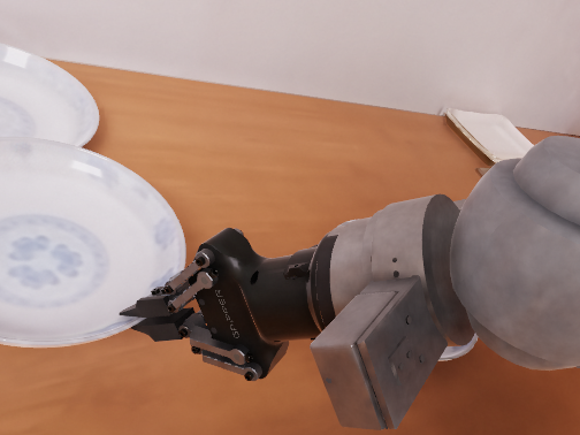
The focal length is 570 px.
**Question:** Could you estimate how far the white plate located at (x=107, y=230) is from the camera?
(A) 48.9 cm
(B) 99.9 cm
**Answer:** (A)

**Question:** I need to know which of the square white dish located at (x=485, y=130) and the spot at (x=395, y=311) is farther from the camera.
(A) the spot at (x=395, y=311)
(B) the square white dish located at (x=485, y=130)
**Answer:** (B)

**Question:** Please compare the spot at (x=242, y=128) and the spot at (x=528, y=268) and say which is nearer to the camera.
(A) the spot at (x=528, y=268)
(B) the spot at (x=242, y=128)
**Answer:** (A)

**Question:** From where this photo was taken, how far away is the spot at (x=264, y=198)?
(A) 15.2 cm
(B) 32.8 cm
(C) 71.1 cm
(D) 153.9 cm
**Answer:** (C)

